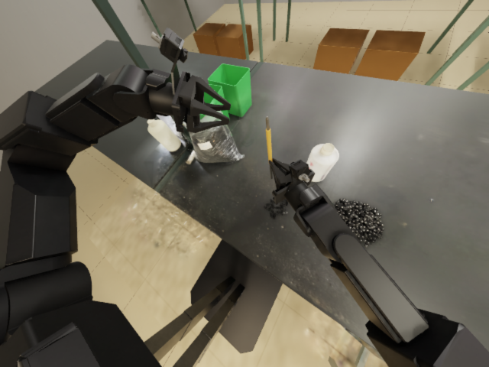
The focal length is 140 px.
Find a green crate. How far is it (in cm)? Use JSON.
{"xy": [234, 95], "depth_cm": 75.7}
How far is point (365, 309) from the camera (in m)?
0.24
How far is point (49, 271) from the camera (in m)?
0.26
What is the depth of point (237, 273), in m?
1.18
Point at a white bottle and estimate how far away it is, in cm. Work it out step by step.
Position in the image: (164, 131)
Edges: (155, 126), (177, 148)
Apparent size = sqrt((177 - 155)^2 + (148 - 126)^2) = 31 px
Actual size: about 16.3 cm
Distance from the camera = focal length * actual size / apparent size = 140 * 16.3 / 31 = 73.6 cm
